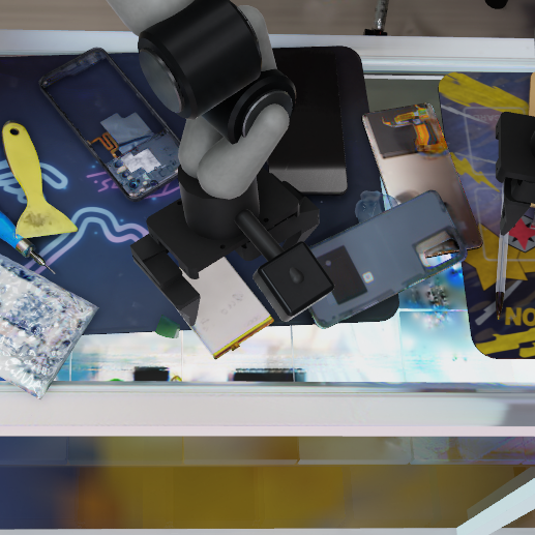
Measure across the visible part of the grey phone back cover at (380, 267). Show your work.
Physical span ≈ 7.2 cm
Opposite edges: (359, 223), (394, 294)
Span in the image = √((394 - 359)² + (294 - 223)²) = 79 px
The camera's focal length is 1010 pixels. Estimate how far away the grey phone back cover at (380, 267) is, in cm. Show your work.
Distance = focal length × physical span / span in the image = 1010 × 7.2 / 79 = 92.1 cm
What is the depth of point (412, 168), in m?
0.95
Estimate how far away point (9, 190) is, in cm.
93.1
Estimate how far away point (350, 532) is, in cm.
137.8
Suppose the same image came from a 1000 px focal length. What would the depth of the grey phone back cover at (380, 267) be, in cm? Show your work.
Distance = focal length × physical span / span in the image = 1000 × 7.2 / 79 = 91.1 cm
